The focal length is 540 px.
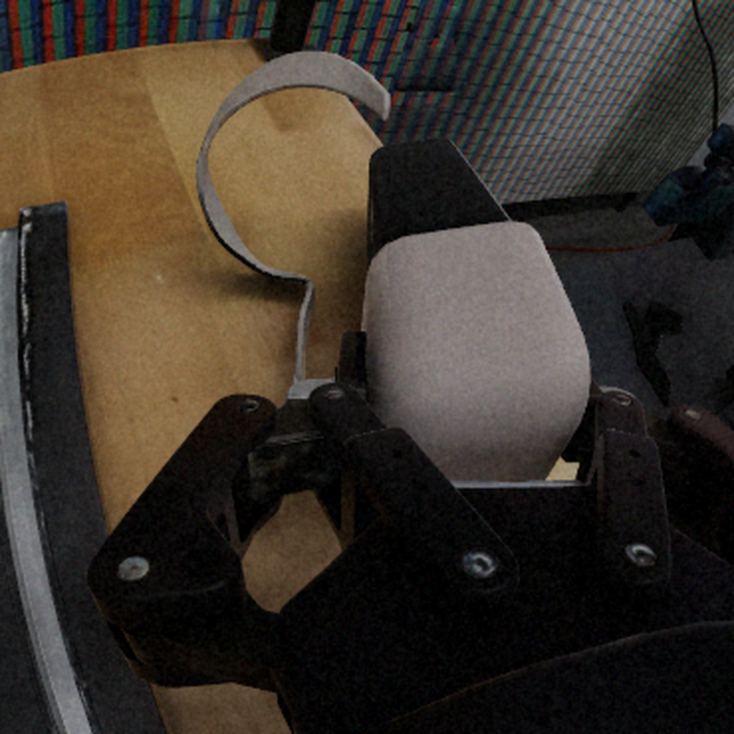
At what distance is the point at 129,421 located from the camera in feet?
0.720

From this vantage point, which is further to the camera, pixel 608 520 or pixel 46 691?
pixel 46 691

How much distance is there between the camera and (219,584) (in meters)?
0.070

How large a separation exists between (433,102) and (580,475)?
955 mm

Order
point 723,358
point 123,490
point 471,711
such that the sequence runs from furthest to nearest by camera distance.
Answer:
point 723,358 > point 123,490 > point 471,711

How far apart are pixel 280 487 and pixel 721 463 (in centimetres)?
10.0

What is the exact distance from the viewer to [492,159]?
116.7 centimetres

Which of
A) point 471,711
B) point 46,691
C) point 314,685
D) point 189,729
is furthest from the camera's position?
point 189,729

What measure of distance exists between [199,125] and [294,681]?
0.347 metres

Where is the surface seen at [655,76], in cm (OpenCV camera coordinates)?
(74.9, -77.2, 113.6)

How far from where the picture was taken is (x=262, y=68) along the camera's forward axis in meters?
0.187

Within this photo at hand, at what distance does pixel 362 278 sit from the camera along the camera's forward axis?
0.298m

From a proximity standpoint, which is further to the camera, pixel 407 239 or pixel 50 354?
pixel 50 354

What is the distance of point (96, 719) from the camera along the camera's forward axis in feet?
0.473

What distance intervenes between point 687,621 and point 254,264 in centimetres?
22.3

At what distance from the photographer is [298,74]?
0.571 ft

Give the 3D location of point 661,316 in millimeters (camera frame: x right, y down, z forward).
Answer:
(219, -40, 360)

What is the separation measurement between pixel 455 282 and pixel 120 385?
162 millimetres

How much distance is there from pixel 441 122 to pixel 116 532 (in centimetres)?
105.6

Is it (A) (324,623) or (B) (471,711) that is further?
(A) (324,623)

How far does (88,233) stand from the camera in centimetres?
25.9

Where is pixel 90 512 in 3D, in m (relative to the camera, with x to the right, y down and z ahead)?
(-0.105, 0.054, 0.181)

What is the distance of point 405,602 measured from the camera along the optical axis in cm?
7.1
